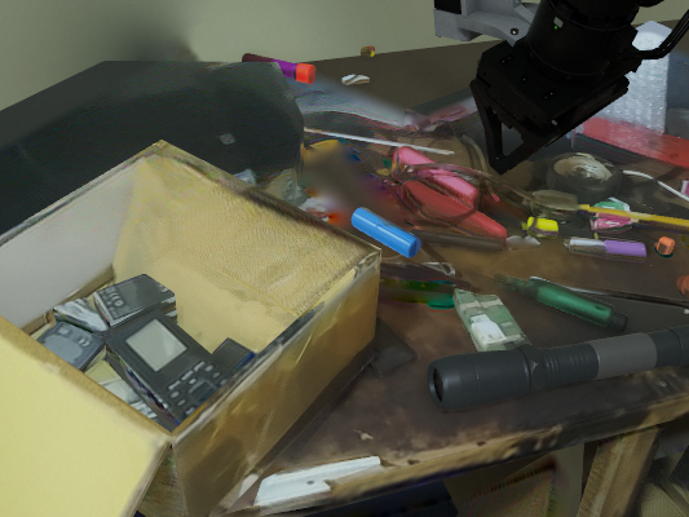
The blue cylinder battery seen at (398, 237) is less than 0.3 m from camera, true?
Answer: No.
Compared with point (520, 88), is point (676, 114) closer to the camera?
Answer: No.
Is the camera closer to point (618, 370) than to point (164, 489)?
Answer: No.
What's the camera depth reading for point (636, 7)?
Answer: Approximately 0.497 m.
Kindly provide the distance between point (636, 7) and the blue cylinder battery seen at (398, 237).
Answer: Approximately 0.278 m.
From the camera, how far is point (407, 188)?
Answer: Approximately 0.769 m.
